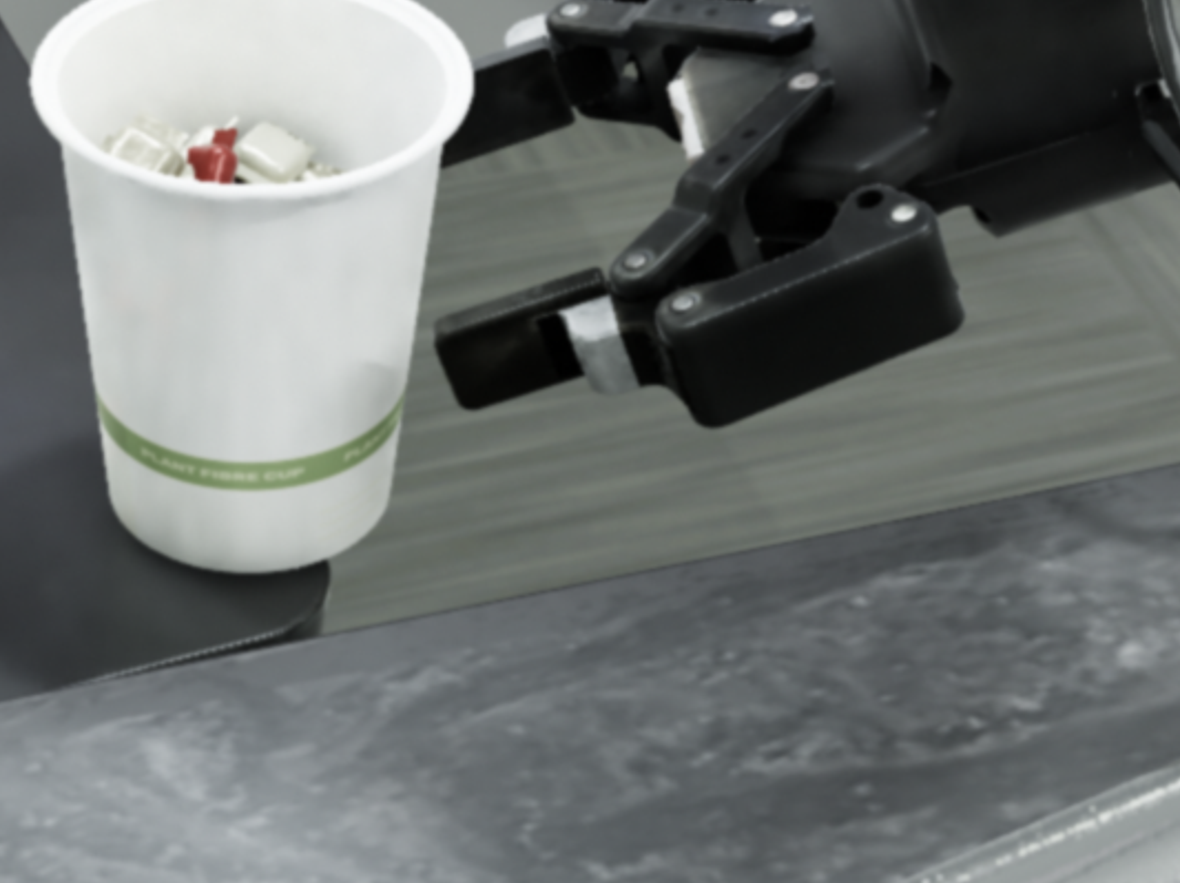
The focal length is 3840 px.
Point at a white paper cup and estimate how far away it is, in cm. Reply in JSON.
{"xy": [291, 198], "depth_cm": 76.3}
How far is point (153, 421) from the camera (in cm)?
81.4
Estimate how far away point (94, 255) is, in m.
0.798
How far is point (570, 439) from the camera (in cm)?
231.9
